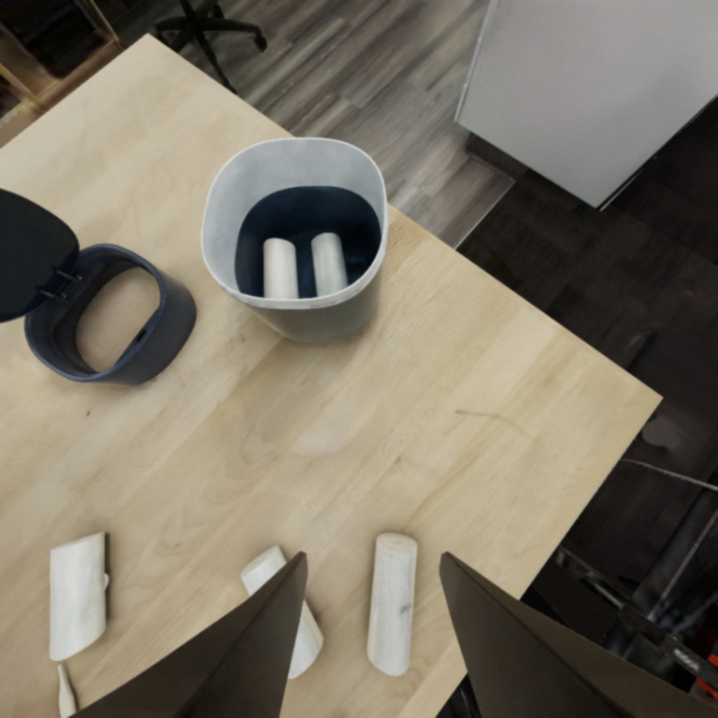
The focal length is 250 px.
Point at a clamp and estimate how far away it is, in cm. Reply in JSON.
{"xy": [686, 655], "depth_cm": 18.4}
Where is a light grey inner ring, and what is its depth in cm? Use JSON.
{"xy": [305, 163], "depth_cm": 20.4}
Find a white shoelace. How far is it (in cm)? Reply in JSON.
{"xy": [68, 708], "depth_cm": 20.9}
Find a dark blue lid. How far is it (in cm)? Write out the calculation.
Position in the image: (58, 298)
Edges: (43, 364), (104, 243)
Size in pixels = sqrt((104 - 43)^2 + (364 - 243)^2) = 136 px
Physical size: about 12.9 cm
Depth = focal length * physical size / size in pixels = 250 * 12.9 / 136 = 23.7 cm
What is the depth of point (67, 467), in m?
0.254
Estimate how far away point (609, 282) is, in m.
1.141
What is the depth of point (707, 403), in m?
1.022
